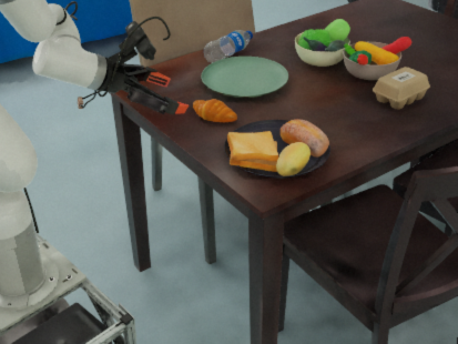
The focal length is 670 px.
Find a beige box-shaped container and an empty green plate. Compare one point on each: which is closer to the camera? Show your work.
Beige box-shaped container: at (400, 84), depth ≈ 181.7 cm
Empty green plate: at (224, 81), depth ≈ 203.6 cm
Depths: 181.7 < 203.6
Answer: beige box-shaped container
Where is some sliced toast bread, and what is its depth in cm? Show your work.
Location: (252, 144)
Edge pixels: (229, 145), (275, 145)
Apparent span = 275 - 229 = 46 px
Real span ≈ 11.2 cm
Depth = focal length * real span / apparent span = 670 * 11.2 / 46 = 163.1 cm
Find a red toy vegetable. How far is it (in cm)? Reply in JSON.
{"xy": [404, 43], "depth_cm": 197.1}
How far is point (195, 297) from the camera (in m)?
2.320
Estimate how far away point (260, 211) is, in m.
1.501
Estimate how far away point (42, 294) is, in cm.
156.0
